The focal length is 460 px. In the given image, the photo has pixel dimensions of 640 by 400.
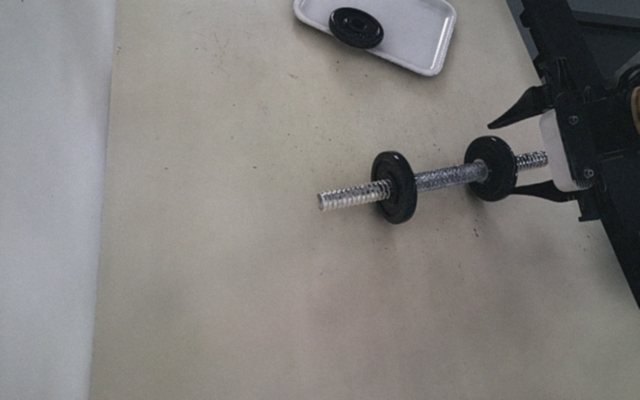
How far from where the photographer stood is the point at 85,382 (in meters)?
0.442

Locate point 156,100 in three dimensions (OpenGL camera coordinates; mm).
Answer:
(-220, 134, -624)

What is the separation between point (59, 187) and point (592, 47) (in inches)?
36.99

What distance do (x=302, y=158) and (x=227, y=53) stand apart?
204mm

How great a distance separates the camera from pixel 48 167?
1.156 ft

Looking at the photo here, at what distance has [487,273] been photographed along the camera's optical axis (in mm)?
623

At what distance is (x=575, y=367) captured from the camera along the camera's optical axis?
59.0 centimetres

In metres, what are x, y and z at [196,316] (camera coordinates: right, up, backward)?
(-0.137, -0.128, -0.512)

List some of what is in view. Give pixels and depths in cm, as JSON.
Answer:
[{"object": "black plate", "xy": [368, 38], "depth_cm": 73.0}, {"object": "silver dumbbell bar", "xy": [432, 181], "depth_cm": 59.7}]

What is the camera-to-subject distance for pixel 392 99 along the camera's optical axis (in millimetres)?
725

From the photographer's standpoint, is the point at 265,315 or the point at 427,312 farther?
the point at 427,312

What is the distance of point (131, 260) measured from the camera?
523mm

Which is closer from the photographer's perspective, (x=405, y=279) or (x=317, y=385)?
(x=317, y=385)

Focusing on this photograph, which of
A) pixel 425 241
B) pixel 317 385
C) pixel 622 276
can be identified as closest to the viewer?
pixel 317 385

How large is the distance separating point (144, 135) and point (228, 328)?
271 millimetres

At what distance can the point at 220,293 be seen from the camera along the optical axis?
0.529 m

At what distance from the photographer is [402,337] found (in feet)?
1.822

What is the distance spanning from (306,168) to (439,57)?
12.81 inches
